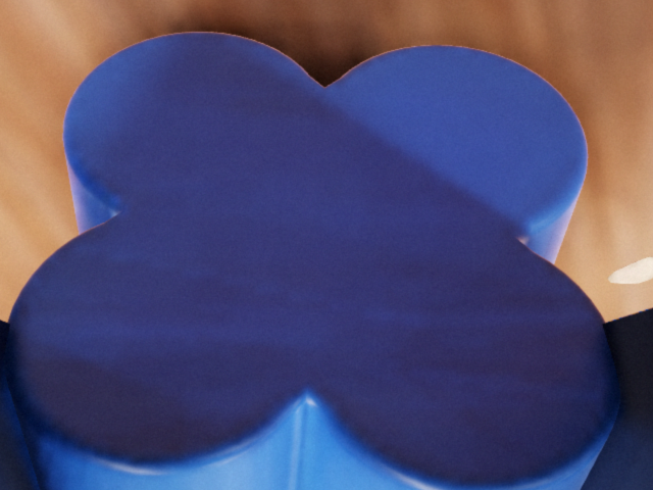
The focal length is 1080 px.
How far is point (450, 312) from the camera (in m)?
0.064
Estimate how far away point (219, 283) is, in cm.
6.6
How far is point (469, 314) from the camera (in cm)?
6.4
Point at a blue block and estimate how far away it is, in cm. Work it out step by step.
Position in the image: (335, 273)
Edge pixels: (13, 304), (594, 304)
Size in pixels = 594 - 13 = 581 px
Actual size: about 3.5 cm
Distance = focal length * actual size / size in pixels = 1080 * 3.5 / 581 = 6.5 cm
